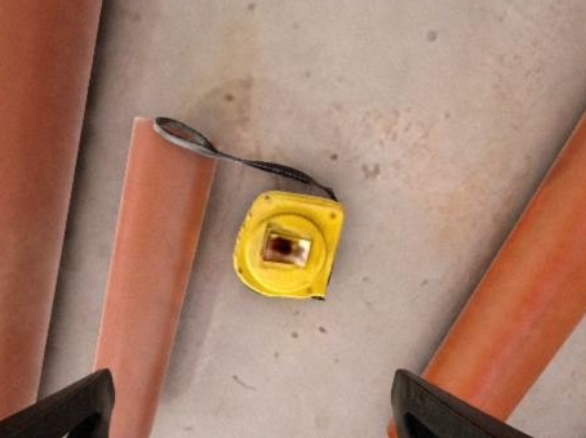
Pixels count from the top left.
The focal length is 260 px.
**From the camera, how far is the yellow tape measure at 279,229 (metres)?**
Close to 0.179 meters.

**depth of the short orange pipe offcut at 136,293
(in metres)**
0.152 meters.

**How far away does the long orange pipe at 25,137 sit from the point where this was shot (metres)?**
Maybe 0.139 meters.

